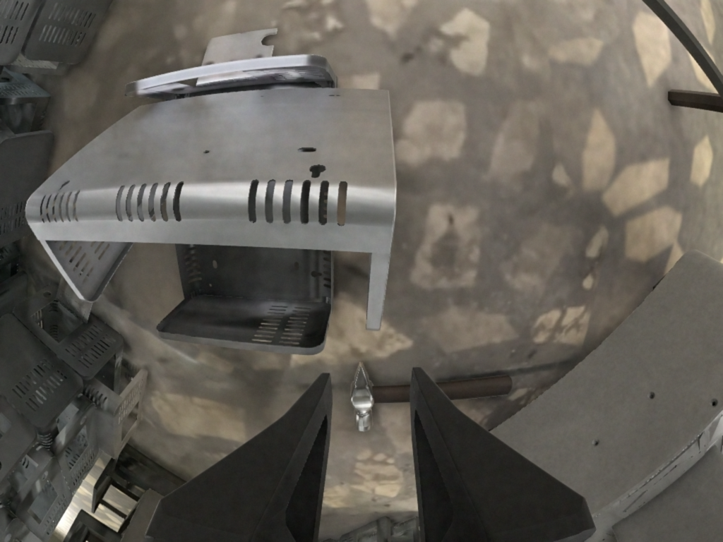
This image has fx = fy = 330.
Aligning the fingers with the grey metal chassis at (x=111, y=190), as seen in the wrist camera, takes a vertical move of 63 mm up.
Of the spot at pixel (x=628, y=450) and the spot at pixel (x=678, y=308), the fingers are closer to the spot at pixel (x=628, y=450).
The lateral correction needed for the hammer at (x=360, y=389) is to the left.
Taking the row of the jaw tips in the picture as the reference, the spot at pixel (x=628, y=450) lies below it.
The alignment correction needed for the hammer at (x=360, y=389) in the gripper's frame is 12 mm to the left and 230 mm down.
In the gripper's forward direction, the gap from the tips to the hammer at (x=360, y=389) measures 221 mm.
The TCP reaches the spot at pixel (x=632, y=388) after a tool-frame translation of 297 mm to the right, 149 mm down and 109 mm forward.
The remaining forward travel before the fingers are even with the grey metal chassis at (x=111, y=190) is 60 mm.
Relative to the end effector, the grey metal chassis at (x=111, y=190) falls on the left.
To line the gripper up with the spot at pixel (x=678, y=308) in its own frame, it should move 372 mm to the right and 70 mm down.
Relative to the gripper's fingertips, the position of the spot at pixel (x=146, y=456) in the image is lower.
